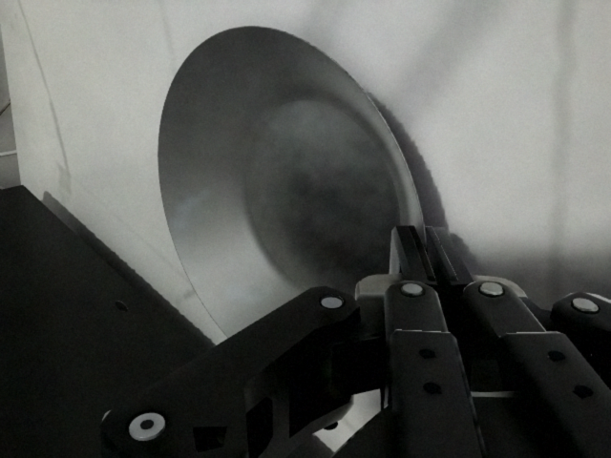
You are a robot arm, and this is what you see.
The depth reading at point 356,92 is 0.160 meters.
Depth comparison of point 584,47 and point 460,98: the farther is point 460,98.
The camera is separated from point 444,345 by 0.097 meters.
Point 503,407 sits 0.094 meters from the camera.
